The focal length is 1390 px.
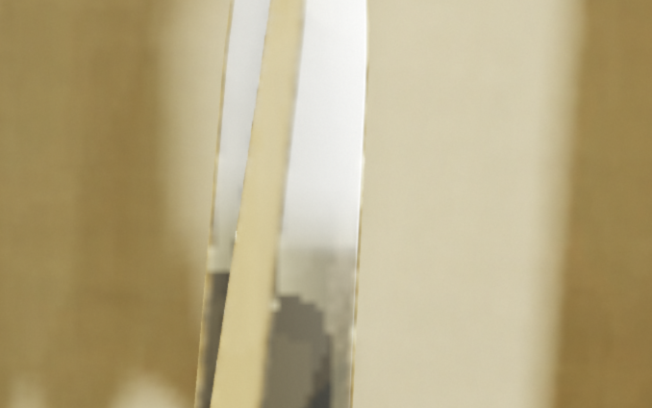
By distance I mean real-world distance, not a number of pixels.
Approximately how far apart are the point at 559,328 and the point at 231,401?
0.101 meters

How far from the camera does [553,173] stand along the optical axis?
0.182 m

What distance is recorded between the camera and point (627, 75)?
0.586ft

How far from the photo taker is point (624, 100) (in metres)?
0.179

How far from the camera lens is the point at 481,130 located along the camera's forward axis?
181 mm

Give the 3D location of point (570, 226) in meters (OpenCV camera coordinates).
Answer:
(0.032, 0.003, 0.184)

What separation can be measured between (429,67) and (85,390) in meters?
0.065

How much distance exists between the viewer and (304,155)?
8.6 cm

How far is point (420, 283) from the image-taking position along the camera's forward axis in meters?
0.186

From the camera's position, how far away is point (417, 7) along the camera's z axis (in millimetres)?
177

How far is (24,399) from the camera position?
193 millimetres

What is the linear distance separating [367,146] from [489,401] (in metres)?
0.039

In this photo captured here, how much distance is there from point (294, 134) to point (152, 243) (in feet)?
0.342

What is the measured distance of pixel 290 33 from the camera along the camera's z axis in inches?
3.27

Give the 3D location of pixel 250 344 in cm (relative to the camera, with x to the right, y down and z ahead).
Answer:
(-0.5, 0.9, 9.1)

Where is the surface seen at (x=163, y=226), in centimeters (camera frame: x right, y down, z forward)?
(-2.2, 0.3, 18.6)

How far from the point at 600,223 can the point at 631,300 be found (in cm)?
1.1
